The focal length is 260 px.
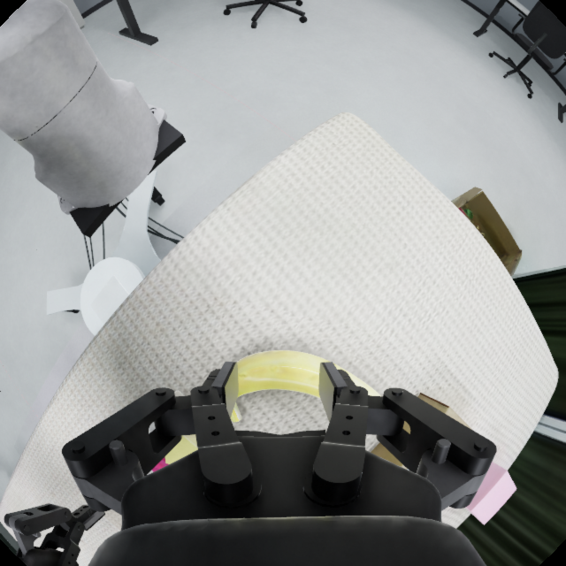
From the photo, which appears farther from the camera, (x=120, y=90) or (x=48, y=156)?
(x=120, y=90)

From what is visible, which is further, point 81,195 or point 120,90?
point 81,195

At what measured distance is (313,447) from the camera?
0.229 ft

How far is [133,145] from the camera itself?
0.736ft

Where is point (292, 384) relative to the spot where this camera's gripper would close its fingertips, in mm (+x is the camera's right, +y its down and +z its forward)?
(11, 33, 75)

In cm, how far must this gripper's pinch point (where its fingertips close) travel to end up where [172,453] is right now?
15.7

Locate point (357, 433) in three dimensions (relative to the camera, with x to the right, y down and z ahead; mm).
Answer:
(22, 45, 67)

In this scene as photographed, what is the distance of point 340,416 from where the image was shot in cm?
7.8

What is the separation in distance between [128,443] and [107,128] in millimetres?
258

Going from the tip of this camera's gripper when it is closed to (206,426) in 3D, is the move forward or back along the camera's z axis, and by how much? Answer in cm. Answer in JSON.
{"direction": "back", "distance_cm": 7.5}

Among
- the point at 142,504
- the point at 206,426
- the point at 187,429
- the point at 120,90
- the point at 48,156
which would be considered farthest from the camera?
the point at 120,90

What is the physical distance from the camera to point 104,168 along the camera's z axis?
8.27 inches

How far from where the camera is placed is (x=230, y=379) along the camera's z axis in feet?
0.411

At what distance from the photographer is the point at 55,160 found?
16.3 cm

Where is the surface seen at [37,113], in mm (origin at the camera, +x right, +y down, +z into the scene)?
(-189, -130, 107)

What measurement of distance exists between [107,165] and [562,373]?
0.859 meters

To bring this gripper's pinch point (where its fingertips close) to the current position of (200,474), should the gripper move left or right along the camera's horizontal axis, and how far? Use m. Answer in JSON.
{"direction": "left", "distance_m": 0.020}

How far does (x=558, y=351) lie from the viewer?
365mm

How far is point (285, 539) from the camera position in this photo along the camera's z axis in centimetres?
1.9

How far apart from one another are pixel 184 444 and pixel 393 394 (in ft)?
0.658

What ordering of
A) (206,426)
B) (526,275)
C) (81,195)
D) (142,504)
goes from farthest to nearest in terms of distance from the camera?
(526,275) > (81,195) > (206,426) > (142,504)

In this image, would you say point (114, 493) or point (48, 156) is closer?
point (114, 493)

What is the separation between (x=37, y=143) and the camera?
0.435 feet

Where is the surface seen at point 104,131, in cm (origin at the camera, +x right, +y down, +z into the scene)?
(-16.8, -14.3, 17.9)

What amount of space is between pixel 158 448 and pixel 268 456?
53mm

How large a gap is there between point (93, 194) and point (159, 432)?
0.268 metres
